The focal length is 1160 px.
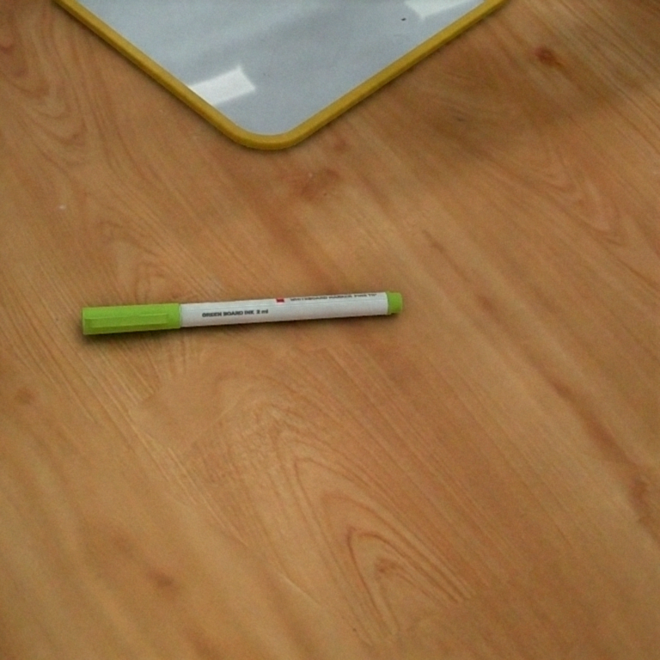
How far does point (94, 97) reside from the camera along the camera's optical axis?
23.10 inches

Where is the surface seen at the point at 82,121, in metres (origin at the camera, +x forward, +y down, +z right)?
(0.576, -0.104, -0.123)

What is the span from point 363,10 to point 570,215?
0.17 m

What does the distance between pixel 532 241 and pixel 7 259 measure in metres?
0.25

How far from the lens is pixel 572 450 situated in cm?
49.5

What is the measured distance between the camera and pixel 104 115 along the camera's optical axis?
0.58 m

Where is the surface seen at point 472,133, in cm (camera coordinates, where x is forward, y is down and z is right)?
(60.3, -10.2, 7.4)

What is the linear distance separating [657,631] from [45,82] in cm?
39.0

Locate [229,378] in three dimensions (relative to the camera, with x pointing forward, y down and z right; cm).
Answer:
(49.6, 2.1, -4.3)

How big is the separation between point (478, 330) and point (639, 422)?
3.22 inches

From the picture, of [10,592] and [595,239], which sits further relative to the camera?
[595,239]

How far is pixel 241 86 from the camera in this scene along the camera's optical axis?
59.8cm

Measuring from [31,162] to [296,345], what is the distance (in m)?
0.16

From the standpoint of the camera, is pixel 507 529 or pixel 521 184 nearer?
pixel 507 529

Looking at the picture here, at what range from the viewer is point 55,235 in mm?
531

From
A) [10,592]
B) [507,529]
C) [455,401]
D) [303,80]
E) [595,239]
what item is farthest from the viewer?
[303,80]

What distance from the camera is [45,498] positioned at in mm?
453

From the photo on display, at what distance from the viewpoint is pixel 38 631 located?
0.42m

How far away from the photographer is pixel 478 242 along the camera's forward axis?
55.9 centimetres

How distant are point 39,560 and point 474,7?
0.40 meters

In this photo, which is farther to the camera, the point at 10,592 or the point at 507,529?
the point at 507,529

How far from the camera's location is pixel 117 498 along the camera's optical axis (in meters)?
0.46

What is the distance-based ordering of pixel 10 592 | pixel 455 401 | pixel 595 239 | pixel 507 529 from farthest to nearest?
pixel 595 239
pixel 455 401
pixel 507 529
pixel 10 592
